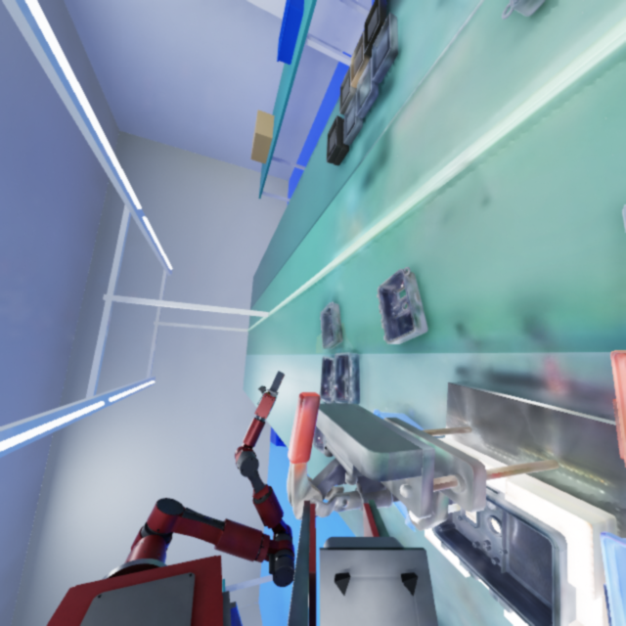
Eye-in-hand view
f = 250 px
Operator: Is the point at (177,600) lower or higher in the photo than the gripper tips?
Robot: lower
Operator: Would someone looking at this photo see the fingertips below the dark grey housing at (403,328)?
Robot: yes
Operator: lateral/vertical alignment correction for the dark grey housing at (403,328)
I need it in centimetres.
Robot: right by 17.7 / up by 11.7
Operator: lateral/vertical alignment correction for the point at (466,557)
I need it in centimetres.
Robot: right by 16.6 / down by 15.6
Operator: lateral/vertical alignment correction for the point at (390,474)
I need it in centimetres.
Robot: right by 4.1 / up by 0.7
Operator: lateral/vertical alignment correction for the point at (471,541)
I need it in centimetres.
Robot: right by 18.7 / down by 15.6
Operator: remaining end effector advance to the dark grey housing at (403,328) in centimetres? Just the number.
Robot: 38.0
